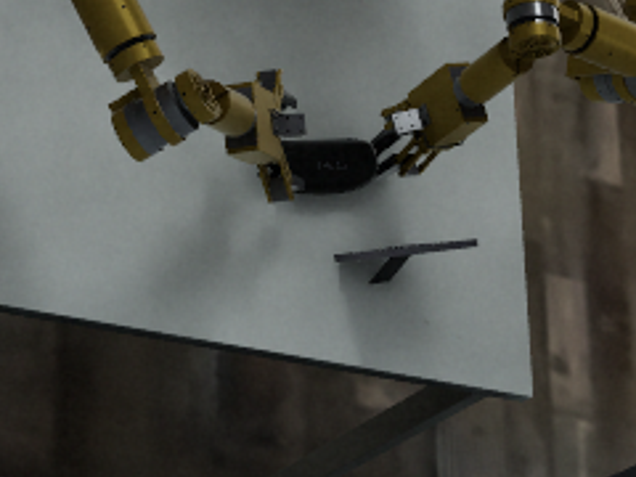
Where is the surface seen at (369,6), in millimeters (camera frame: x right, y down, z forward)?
(72, -323, 2905)

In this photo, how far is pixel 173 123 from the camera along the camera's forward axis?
2281 mm

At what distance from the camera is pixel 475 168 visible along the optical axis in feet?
9.494

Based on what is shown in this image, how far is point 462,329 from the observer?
278.0 cm

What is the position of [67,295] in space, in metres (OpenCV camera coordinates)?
(-0.298, 0.068, 2.506)

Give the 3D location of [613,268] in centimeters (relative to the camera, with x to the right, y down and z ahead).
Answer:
(56.5, 5.8, 397.3)

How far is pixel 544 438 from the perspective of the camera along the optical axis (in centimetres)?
374.3

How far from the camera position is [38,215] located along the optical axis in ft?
8.288

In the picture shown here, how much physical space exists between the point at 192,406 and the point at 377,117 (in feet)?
2.538

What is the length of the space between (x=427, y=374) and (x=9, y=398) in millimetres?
820

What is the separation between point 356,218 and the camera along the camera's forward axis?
2760mm

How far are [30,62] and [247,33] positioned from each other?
12.77 inches

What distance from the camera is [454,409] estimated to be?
291.6cm

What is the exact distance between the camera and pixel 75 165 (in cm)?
257.7

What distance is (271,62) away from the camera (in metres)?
2.785

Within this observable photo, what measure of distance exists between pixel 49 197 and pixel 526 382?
701 mm

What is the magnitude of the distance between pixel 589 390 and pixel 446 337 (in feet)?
3.716
